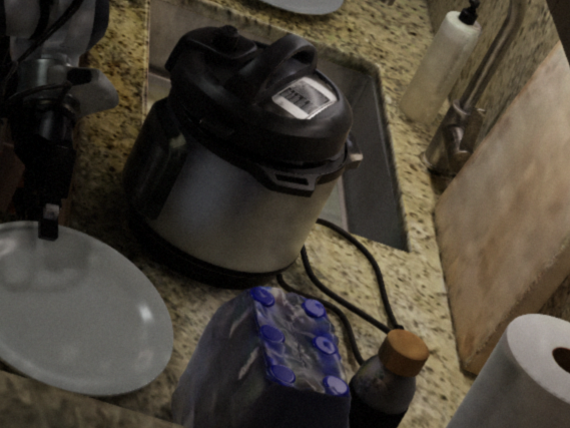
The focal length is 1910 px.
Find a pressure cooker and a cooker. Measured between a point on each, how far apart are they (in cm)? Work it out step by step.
Pressure cooker: pixel (218, 223), depth ≈ 228.5 cm
Cooker: pixel (271, 113), depth ≈ 225.2 cm
Difference in the image plane ≈ 14.6 cm
Depth difference = 228.5 - 225.2 = 3.3 cm
Total distance = sqrt(difference in the image plane^2 + depth difference^2) = sqrt(14.6^2 + 3.3^2) = 15.0 cm
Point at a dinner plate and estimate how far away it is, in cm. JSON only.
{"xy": [79, 302], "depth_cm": 218.8}
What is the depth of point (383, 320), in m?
2.451
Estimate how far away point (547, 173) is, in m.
2.454
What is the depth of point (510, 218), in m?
2.493
